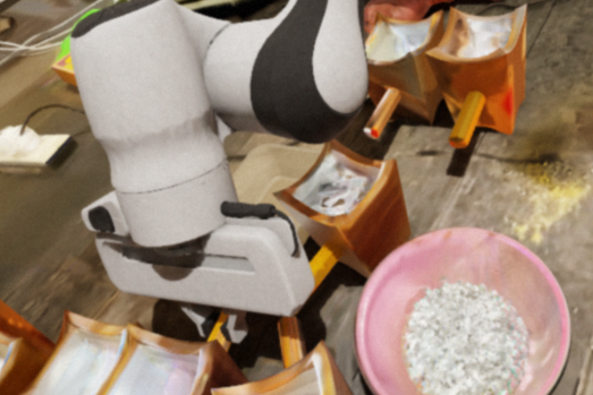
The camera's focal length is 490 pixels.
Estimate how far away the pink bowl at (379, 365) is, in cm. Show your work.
Real span ≈ 17.4 cm
Edge pixels: (352, 332), (571, 332)
Span in pixels = 571 − 352 = 219 px
Distance from the camera = focal length × real span ÷ span in pixels = 490 × 17.4 ÷ 219 = 38.9 cm
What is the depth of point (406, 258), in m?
0.469
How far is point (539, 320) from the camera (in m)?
0.422
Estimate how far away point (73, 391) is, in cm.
42.7
